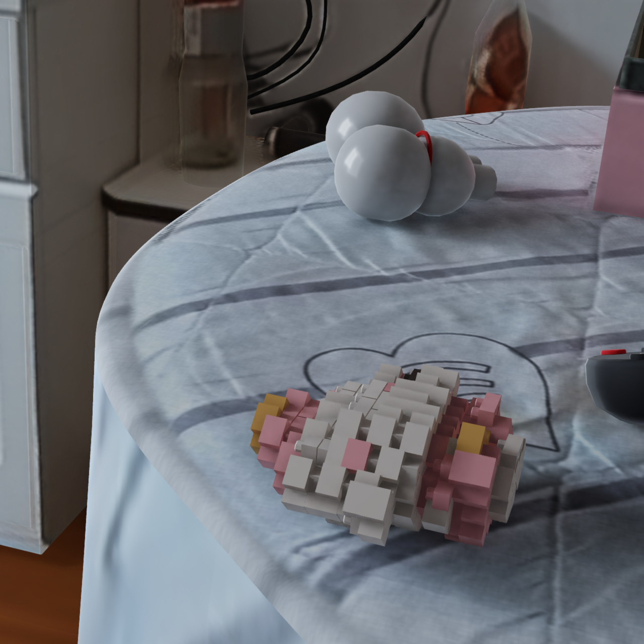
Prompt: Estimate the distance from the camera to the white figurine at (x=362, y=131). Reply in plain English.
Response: The white figurine at (x=362, y=131) lies at roughly 428 millimetres from the camera.

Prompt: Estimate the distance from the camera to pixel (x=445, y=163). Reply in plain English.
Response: Pixel (x=445, y=163) lies at roughly 432 millimetres from the camera.

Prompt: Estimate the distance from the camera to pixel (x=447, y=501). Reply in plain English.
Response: Pixel (x=447, y=501) lies at roughly 234 millimetres from the camera.

